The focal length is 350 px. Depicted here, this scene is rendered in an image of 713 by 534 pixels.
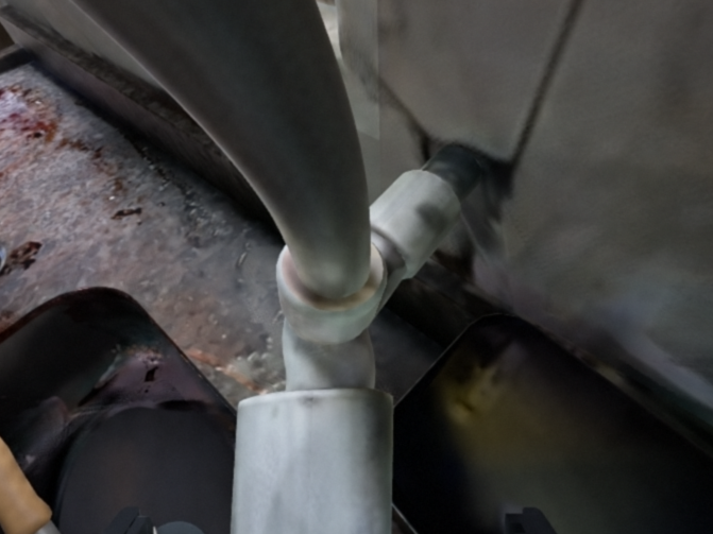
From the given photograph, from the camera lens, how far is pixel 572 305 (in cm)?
18.0

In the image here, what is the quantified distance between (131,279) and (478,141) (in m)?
0.323

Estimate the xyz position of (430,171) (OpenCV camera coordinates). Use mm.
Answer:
(30, -41, 144)

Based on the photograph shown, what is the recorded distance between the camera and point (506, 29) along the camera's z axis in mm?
107

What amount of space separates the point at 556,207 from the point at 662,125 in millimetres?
46

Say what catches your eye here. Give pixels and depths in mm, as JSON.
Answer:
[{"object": "white pipe fitting", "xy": [327, 493], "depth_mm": 82}]

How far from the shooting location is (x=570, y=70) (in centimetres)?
10.5

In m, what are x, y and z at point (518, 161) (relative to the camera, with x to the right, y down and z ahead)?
(0.063, -0.043, 0.139)

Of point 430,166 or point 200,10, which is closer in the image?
point 200,10

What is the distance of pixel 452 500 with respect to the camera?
0.435ft

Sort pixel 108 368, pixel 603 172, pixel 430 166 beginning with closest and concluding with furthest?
pixel 603 172, pixel 430 166, pixel 108 368

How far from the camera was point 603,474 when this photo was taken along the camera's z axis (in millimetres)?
134

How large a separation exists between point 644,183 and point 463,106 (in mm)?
66

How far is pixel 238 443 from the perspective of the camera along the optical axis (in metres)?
0.096

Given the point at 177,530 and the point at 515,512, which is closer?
the point at 515,512

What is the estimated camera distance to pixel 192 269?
1.076 feet

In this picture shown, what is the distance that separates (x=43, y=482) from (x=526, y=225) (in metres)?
0.491

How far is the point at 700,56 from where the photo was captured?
85mm
